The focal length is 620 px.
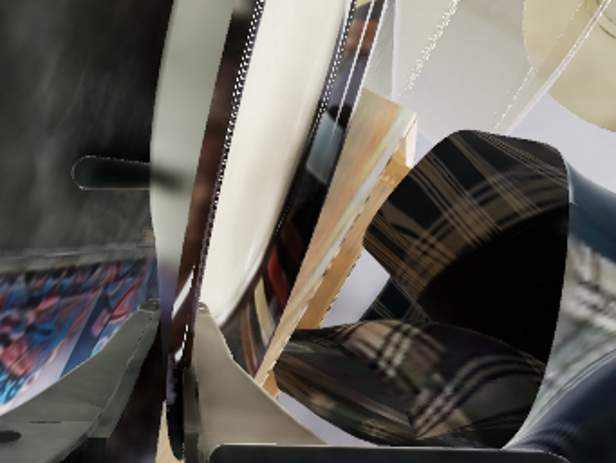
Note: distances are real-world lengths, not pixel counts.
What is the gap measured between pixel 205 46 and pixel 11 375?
0.14 m

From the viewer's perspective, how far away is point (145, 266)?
9.30 inches

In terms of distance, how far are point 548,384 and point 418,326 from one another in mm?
136

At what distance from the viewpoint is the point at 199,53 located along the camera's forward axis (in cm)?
8.8

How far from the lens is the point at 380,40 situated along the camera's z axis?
44.4cm

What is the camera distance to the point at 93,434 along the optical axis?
0.07m

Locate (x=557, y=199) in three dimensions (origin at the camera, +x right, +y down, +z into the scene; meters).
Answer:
(0.114, -0.014, 0.318)

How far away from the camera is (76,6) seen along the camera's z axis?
126 mm

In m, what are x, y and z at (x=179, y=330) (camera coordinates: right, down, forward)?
(-0.020, 0.015, 0.092)

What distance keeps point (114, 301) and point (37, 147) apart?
0.327 feet

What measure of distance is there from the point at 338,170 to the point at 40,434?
0.976 ft

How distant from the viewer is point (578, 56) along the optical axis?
14.72 inches

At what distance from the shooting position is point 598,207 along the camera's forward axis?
220 mm

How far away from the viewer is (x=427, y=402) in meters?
0.30

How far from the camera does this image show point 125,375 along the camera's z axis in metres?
0.09

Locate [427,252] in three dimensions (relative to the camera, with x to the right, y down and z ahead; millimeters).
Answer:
(77, 15, 442)
